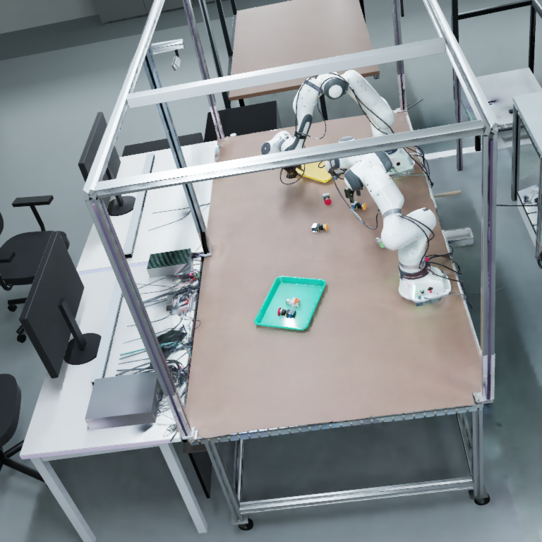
(1) Check whether the point at [456, 242] lies at a greater depth than the point at [238, 492].
Solution: yes
(2) Between the green tray at pixel [305, 313] and the point at [256, 197], what's the distance? Report lengths in feet. Digits only.
Solution: 3.5
(3) Need the farther of the point at [256, 197] and the green tray at pixel [305, 313] from the camera.
Solution: point at [256, 197]
(4) Is the separation between the point at [345, 406] and the camera under 4 ft?
Solution: no
(5) Which is nearer to us in this shot, the point at [471, 87] or the point at [533, 514]?
Solution: point at [471, 87]
